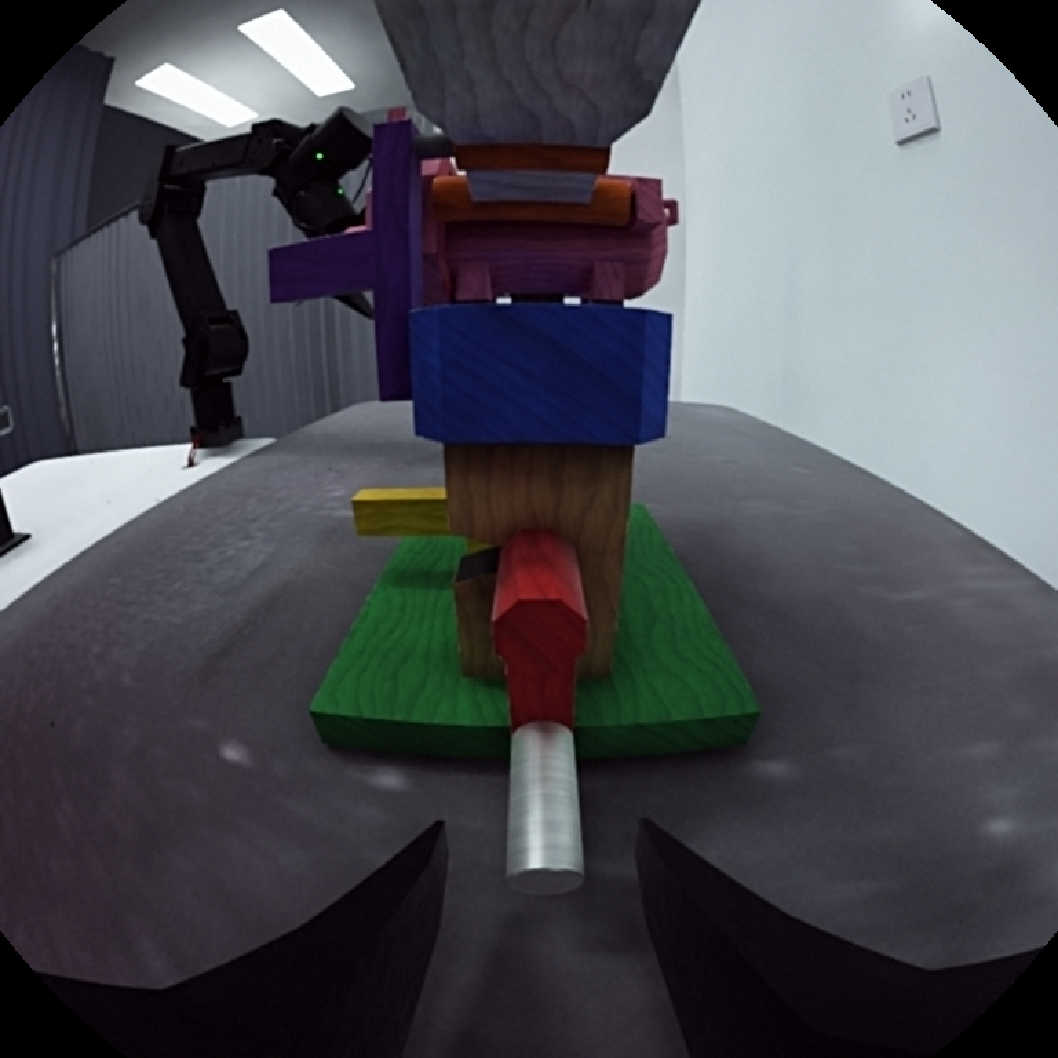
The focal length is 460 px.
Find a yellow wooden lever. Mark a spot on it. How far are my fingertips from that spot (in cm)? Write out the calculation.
Where the fingertips would meet: at (542, 847), depth ≈ 7.4 cm
Yellow wooden lever: at (389, 509), depth ≈ 17.1 cm
Ahead = object depth − fingertip depth = 17.1 − 7.4 = 9.7 cm
Right of the fingertips ≈ -5.7 cm
Down from the fingertips ≈ -7.0 cm
Straight-line distance = √(ahead² + right² + down²) = √(9.7² + (-5.7)² + (-7.0)²) = 13.3 cm
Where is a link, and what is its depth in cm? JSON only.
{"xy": [371, 261], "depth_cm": 8.5}
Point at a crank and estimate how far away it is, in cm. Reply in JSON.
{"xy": [553, 847], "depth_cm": 6.5}
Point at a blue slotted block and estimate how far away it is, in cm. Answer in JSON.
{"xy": [569, 380], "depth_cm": 8.6}
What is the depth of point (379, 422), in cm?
60.4
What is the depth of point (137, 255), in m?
0.922
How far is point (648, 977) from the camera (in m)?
0.060
